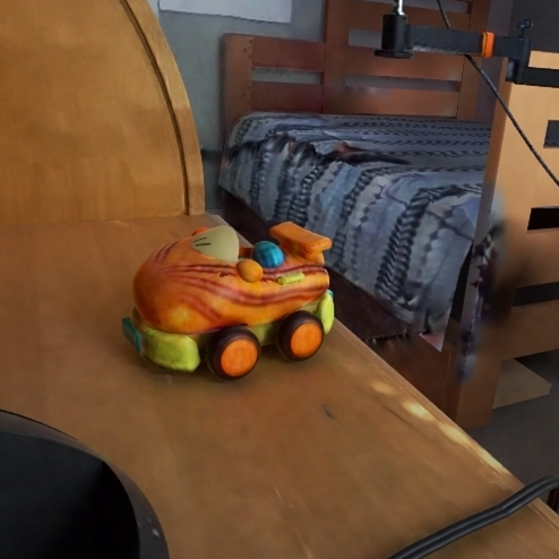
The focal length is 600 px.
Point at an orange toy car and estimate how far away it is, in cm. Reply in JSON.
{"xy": [221, 294], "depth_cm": 31.1}
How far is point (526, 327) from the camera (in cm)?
154.0
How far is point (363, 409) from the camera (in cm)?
30.6
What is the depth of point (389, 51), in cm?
54.6
